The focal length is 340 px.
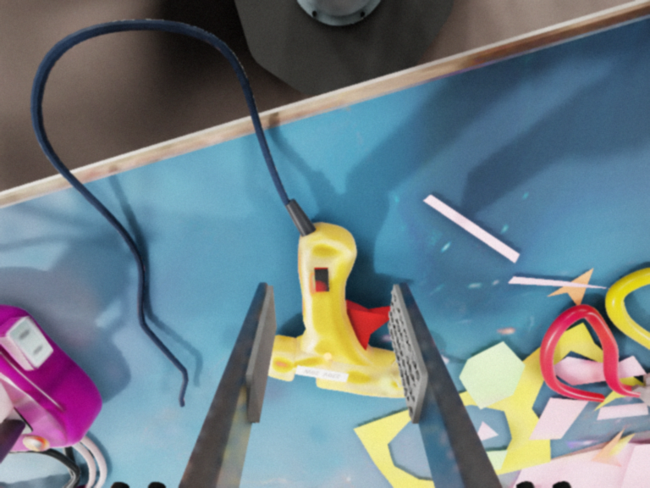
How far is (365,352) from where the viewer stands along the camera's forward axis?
0.673 feet

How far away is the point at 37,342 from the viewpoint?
0.20m

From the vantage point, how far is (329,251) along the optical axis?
165mm

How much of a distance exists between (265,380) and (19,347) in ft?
0.53

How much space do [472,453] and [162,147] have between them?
0.17 metres

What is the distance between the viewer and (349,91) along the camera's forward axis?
157mm

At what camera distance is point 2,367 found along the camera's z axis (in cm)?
19.1

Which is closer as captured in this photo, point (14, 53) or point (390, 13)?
point (390, 13)

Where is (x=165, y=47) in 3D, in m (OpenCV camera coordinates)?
(-0.366, -0.452, 0.782)

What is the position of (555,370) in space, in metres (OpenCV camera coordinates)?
(0.159, 0.087, 0.235)

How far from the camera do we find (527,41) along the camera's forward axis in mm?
147

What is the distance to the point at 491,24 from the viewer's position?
763 millimetres

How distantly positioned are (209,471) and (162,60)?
930 mm

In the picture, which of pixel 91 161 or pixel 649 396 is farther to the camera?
pixel 91 161

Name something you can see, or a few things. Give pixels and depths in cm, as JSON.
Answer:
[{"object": "yellow glue gun", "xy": [323, 266], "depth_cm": 17.0}, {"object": "green paper scrap", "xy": [499, 363], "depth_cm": 23.1}, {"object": "paper cutout", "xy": [564, 411], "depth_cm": 25.6}, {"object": "scissors", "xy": [550, 343], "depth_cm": 21.4}, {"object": "dark cord", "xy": [53, 56], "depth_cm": 13.3}]

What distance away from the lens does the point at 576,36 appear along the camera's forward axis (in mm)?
145

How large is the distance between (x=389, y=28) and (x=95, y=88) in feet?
2.31

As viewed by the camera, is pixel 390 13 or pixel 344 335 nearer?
pixel 344 335
